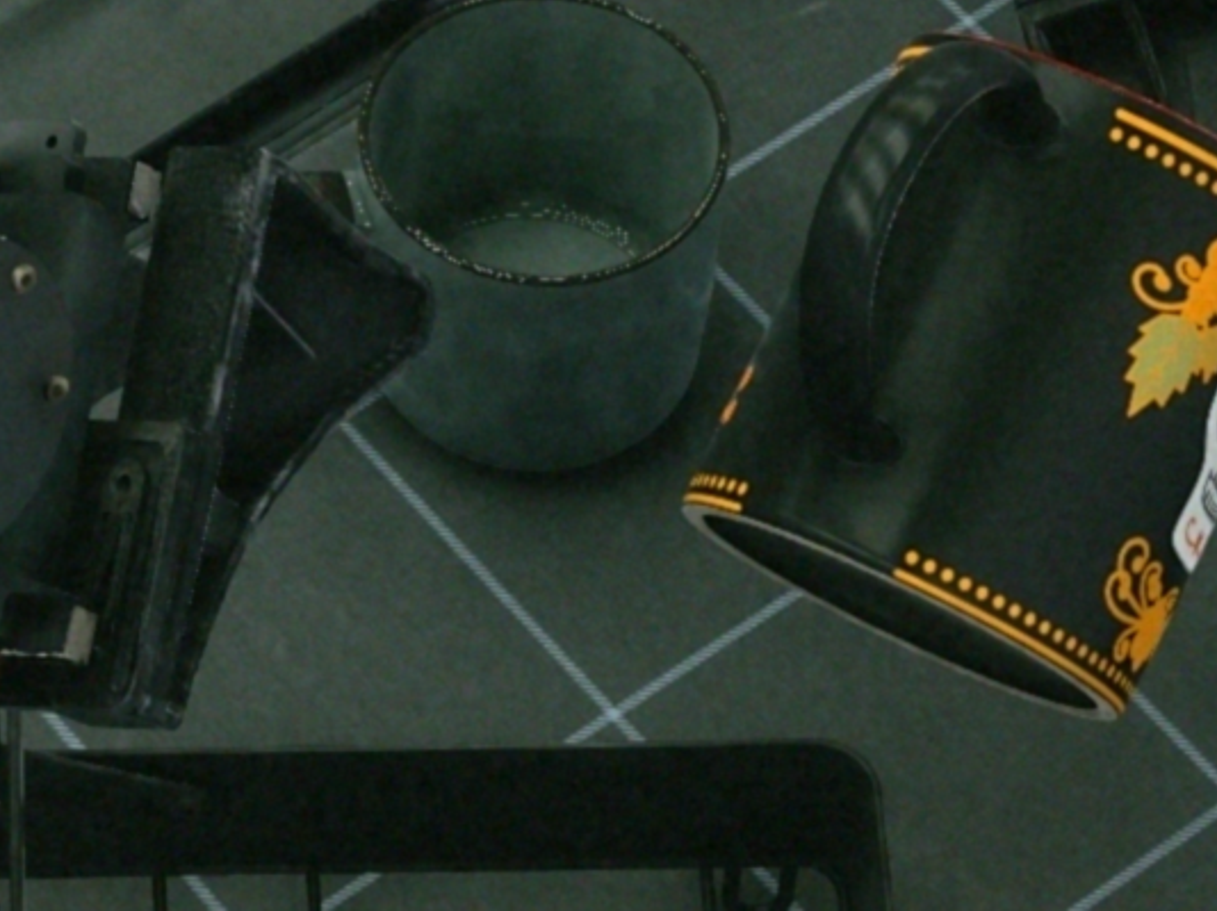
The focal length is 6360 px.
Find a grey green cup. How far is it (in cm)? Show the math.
Location: (513, 108)
Edge pixels: (460, 2), (631, 445)
Size in pixels = sqrt((631 - 460)^2 + (445 - 2)^2) = 475 px
Real size ≈ 11.7 cm
Distance = focal length * real size / size in pixels = 6360 * 11.7 / 475 = 156.7 cm
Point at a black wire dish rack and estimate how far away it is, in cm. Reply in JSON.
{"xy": [267, 800], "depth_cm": 145.8}
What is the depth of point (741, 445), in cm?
132.9
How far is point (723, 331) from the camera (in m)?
1.603
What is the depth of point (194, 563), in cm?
107.5
